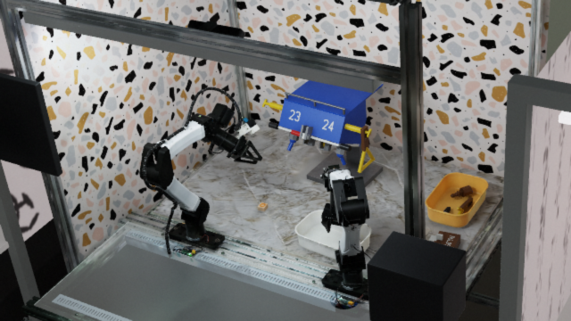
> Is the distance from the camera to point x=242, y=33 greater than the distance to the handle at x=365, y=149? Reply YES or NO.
NO.
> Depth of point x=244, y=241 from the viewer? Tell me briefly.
The depth of point x=244, y=241 is 3.44 meters.
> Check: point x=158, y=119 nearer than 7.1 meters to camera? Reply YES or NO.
YES.
